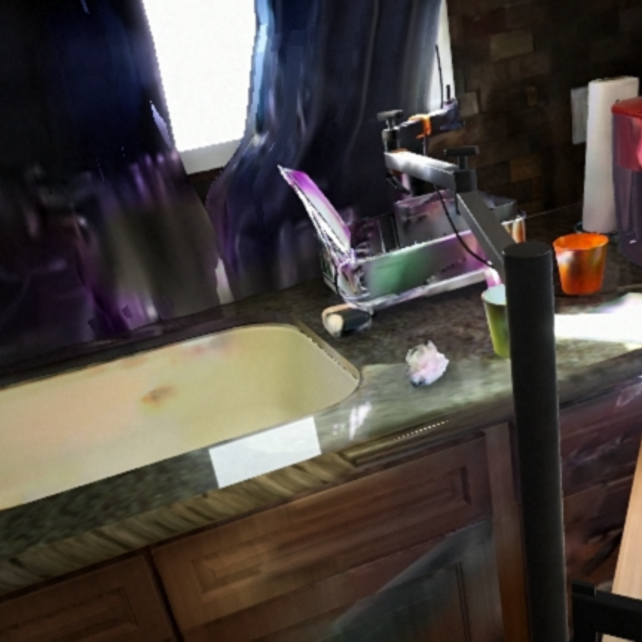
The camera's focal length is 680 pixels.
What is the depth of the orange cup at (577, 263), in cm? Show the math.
Real span ~ 7.1 cm
Endpoints: (557, 263), (604, 263)
Span in the image = 604 - 557 = 47 px
Depth = focal length * real span / span in the image = 680 * 7.1 / 47 = 102.7 cm
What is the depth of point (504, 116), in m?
1.415
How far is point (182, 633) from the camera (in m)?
0.860
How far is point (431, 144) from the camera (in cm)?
138.7
